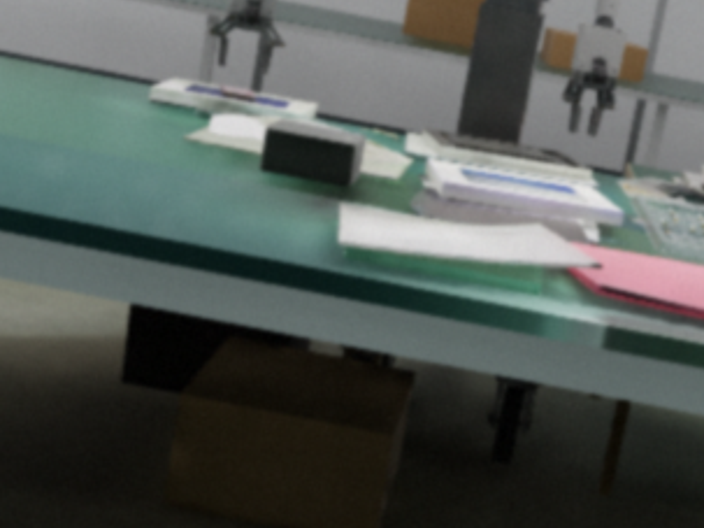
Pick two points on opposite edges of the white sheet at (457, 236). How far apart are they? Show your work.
Actual size: about 31.8 cm
Edges: (339, 224), (578, 250)
Size in the image = sqrt((578 - 339)^2 + (250 - 224)^2) = 240 px
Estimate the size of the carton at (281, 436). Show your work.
Actual size: about 42.2 cm
Edges: (176, 416), (399, 459)
Size in the image = sqrt((399 - 176)^2 + (459 - 416)^2) = 227 px
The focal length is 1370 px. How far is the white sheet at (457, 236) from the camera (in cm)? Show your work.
Distance from the camera = focal length * actual size / size in the image = 1370 * 31.8 / 240 = 181.5 cm
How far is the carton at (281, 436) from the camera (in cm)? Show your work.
Distance from the camera = focal length * actual size / size in the image = 1370 * 42.2 / 227 = 254.7 cm
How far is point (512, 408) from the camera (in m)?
2.978
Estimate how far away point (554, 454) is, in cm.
320.6
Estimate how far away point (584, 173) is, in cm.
267.6
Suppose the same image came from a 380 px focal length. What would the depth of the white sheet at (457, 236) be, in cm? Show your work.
Distance from the camera = focal length * actual size / size in the image = 380 * 31.8 / 240 = 50.4 cm
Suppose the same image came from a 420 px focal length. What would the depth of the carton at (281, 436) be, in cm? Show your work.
Distance from the camera = focal length * actual size / size in the image = 420 * 42.2 / 227 = 78.1 cm
